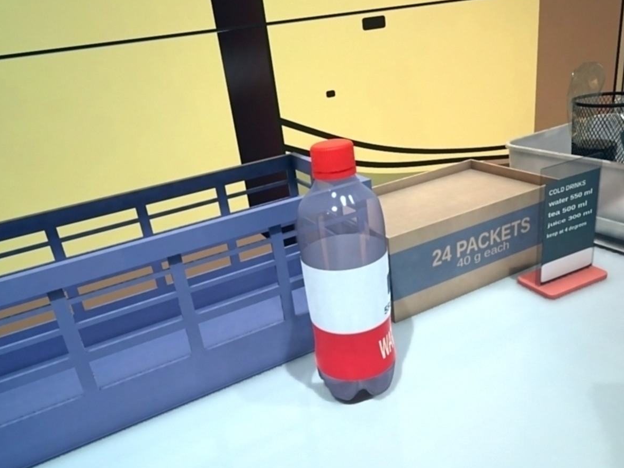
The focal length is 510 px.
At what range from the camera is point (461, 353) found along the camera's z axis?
0.436 meters

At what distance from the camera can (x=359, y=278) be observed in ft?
1.136

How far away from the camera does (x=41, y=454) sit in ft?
1.236

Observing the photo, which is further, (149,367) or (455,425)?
(149,367)

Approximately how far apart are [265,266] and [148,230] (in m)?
0.162

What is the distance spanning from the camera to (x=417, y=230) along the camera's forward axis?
1.541ft

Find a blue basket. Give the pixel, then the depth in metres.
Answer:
(137, 343), 0.386 metres

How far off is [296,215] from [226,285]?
19.3cm

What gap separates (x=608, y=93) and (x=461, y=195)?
0.812 feet

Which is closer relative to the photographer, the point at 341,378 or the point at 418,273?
the point at 341,378

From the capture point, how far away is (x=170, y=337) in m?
0.515

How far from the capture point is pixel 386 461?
339 millimetres

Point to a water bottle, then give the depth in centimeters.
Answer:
(353,298), 35.1 centimeters

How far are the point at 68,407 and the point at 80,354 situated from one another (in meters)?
0.043

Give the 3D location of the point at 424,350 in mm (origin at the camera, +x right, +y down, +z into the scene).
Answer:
(99, 102, 447)

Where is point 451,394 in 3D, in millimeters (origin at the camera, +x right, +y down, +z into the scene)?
(107, 124, 390)

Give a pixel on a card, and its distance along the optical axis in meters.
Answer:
(567, 249), 0.506 meters

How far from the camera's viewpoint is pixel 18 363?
49.4 cm

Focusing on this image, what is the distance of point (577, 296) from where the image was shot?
1.622 ft

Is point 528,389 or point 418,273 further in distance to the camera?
point 418,273

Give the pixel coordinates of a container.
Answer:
[608, 239]
